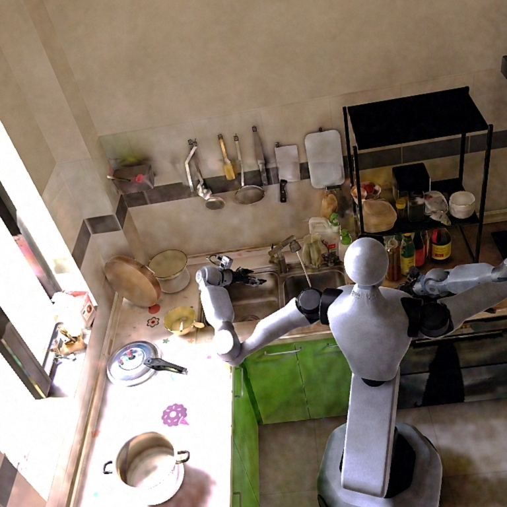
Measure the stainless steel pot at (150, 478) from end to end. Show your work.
Physical size ≈ 26.5 cm
Edges: (122, 441), (178, 488)
Size in the image = sqrt((178 - 122)^2 + (488 - 441)^2) = 73 px
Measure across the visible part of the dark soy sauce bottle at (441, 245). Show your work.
Physical size ≈ 9.5 cm
Edges: (429, 245), (450, 245)
Size in the image = 450 - 429 = 21 px
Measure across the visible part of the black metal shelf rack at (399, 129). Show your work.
Physical size ≈ 51.9 cm
Edges: (355, 186), (488, 173)
Size in the image = sqrt((488 - 355)^2 + (186 - 173)^2) = 134 px
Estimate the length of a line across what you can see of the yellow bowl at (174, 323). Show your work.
Physical size ≈ 15.1 cm
Edges: (165, 326), (195, 315)
Size in the image = sqrt((195 - 165)^2 + (326 - 315)^2) = 32 px
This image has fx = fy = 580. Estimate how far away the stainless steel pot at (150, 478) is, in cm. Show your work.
Depth = focal length * physical size / size in the image = 580 * 26.5 / 73 = 210.5 cm
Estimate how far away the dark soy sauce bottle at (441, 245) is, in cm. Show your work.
Depth = focal length * physical size / size in the image = 580 * 9.5 / 21 = 262.4 cm
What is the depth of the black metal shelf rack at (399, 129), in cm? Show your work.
Depth = focal length * physical size / size in the image = 580 * 51.9 / 134 = 224.6 cm
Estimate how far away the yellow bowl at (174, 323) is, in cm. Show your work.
Depth = focal length * physical size / size in the image = 580 * 15.1 / 32 = 273.7 cm
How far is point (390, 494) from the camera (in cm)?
245.0
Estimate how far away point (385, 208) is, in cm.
248.7
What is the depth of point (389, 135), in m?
2.230
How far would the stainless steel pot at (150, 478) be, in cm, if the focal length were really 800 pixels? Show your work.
Depth = focal length * physical size / size in the image = 800 * 26.5 / 73 = 290.4 cm
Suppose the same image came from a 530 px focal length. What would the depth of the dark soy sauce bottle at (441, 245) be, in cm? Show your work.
Depth = focal length * physical size / size in the image = 530 * 9.5 / 21 = 239.8 cm
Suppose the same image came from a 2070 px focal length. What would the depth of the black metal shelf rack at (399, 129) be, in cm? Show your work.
Depth = focal length * physical size / size in the image = 2070 * 51.9 / 134 = 801.7 cm
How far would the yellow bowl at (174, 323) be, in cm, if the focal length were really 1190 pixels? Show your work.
Depth = focal length * physical size / size in the image = 1190 * 15.1 / 32 = 561.5 cm
